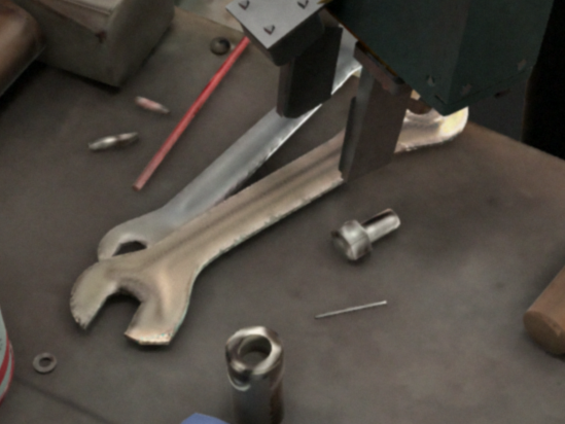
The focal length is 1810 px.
Does the camera see the thin red rod located at <215, 79> at a greater distance than the metal socket located at <243, 357>? (yes/no)
yes
Does the camera see the flat wrench located at <231, 222> at a greater distance than the surface at <549, 146>? (yes/no)
no
Range to the short silver bolt located at <356, 239>? A rough figure will do. Use a full sentence.
In this image, the depth of the short silver bolt located at <356, 239> is roughly 74 centimeters.
Is the surface at <367, 325> less than 100 centimeters out from the lens? (yes/no)
yes
Find the distance between the surface at <560, 234> and the camera. A rough figure will do. Use a full sentence.
The camera sees the surface at <560, 234> at a depth of 75 centimeters.
the depth at the surface at <502, 209>? A rough figure will do. Use a full sentence.
The surface at <502, 209> sits 76 centimeters from the camera.
